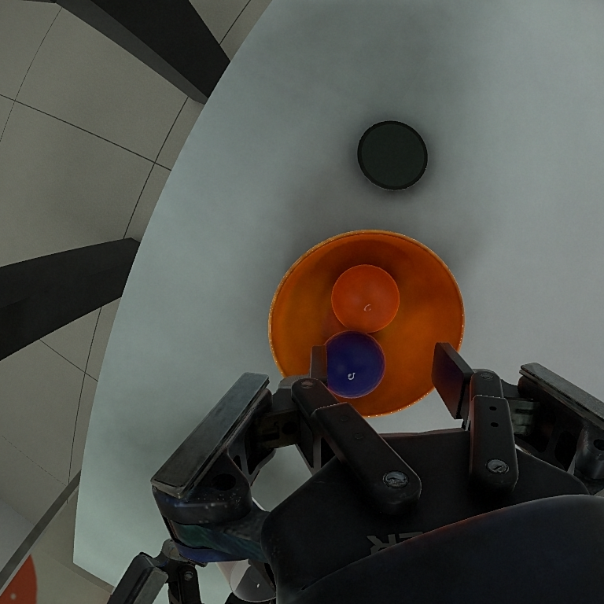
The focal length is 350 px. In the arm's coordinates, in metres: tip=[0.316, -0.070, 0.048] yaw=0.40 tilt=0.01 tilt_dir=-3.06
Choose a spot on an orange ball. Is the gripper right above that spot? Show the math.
Orange ball: pixel (365, 305)
Spot straight below the gripper: (369, 331)
Offset right in the image ≈ -0.004 m
Offset up in the image ≈ 0.018 m
Image right, in the arm's axes = (cos(yaw), sin(yaw)) = (cos(0.40), sin(0.40)) = (0.921, 0.389)
Image up, in the arm's axes = (-sin(yaw), cos(yaw)) = (-0.389, 0.921)
Move = offset right · image right + offset up · image up = -0.004 · (0.921, 0.389) + 0.018 · (-0.389, 0.921) = (-0.011, 0.015) m
Target = tip + move = (0.316, -0.070) + (-0.011, 0.015) = (0.305, -0.055) m
Length of the move = √((-0.011)² + 0.015²) = 0.019 m
Lined up (within 0.02 m)? 0.019 < 0.02, so yes
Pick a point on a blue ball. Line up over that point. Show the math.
Blue ball: pixel (367, 359)
Spot straight below the gripper: (369, 331)
Offset right in the image ≈ -0.002 m
Offset up in the image ≈ -0.011 m
Image right, in the arm's axes = (cos(yaw), sin(yaw)) = (cos(0.40), sin(0.40)) = (0.921, 0.389)
Image up, in the arm's axes = (-sin(yaw), cos(yaw)) = (-0.389, 0.921)
Move = offset right · image right + offset up · image up = -0.002 · (0.921, 0.389) + (-0.011) · (-0.389, 0.921) = (0.002, -0.011) m
Target = tip + move = (0.316, -0.070) + (0.002, -0.011) = (0.318, -0.081) m
Length of the move = √(0.002² + (-0.011)²) = 0.011 m
Lined up already (within 0.02 m)? 0.011 < 0.02, so yes
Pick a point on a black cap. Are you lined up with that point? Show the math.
Black cap: pixel (382, 149)
Spot straight below the gripper: (369, 331)
Offset right in the image ≈ 0.012 m
Offset up in the image ≈ 0.111 m
Image right, in the arm's axes = (cos(yaw), sin(yaw)) = (cos(0.40), sin(0.40)) = (0.921, 0.389)
Image up, in the arm's axes = (-sin(yaw), cos(yaw)) = (-0.389, 0.921)
Move = offset right · image right + offset up · image up = 0.012 · (0.921, 0.389) + 0.111 · (-0.389, 0.921) = (-0.032, 0.107) m
Target = tip + move = (0.316, -0.070) + (-0.032, 0.107) = (0.284, 0.037) m
Length of the move = √((-0.032)² + 0.107²) = 0.112 m
Lined up (within 0.02 m)? 0.112 ≥ 0.02, so no
